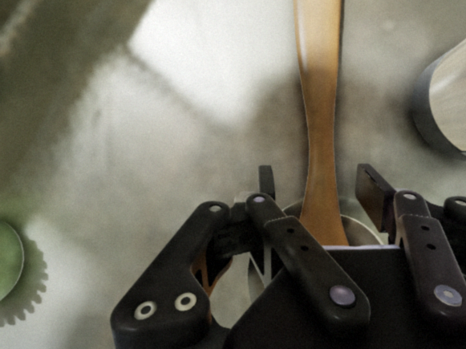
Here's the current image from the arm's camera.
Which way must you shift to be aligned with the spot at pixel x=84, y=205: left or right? left
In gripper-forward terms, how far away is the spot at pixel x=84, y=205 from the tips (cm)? 1.5 cm
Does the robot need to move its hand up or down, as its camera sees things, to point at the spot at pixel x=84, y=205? down
